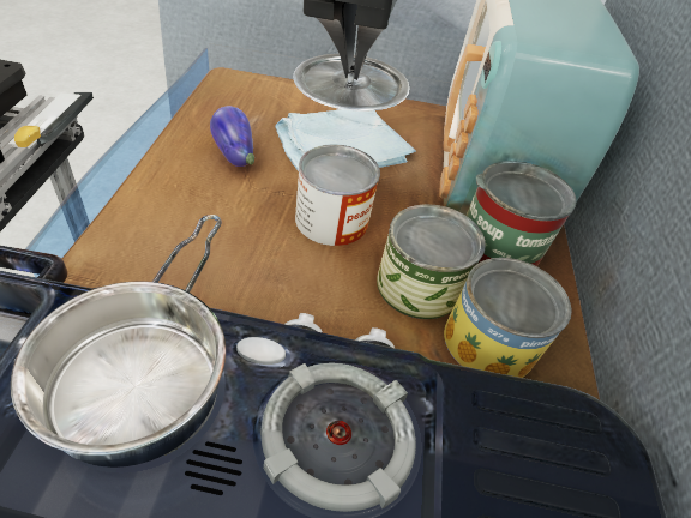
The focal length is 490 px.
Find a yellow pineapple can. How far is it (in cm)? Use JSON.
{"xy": [512, 350], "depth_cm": 31.5}
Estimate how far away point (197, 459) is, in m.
0.252
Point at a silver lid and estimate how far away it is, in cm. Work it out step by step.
Position in the image: (342, 92)
Edge pixels: (293, 77), (408, 88)
Size in the image = sqrt((408 - 293)**2 + (88 - 77)**2) = 116 px
True size ~ 9.8 cm
Depth = focal length * true size / size in the image = 490 * 9.8 / 116 = 41.4 cm
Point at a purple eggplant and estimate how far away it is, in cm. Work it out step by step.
Position in the image: (226, 126)
Edge pixels: (214, 141), (251, 132)
Size in the image = sqrt((251 - 214)**2 + (141 - 132)**2) = 38 px
True size ~ 3.7 cm
Depth = focal length * true size / size in the image = 490 * 3.7 / 38 = 47.7 cm
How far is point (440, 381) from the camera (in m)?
0.291
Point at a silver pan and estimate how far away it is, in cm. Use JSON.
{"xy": [122, 354], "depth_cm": 27.6}
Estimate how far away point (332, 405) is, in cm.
27.4
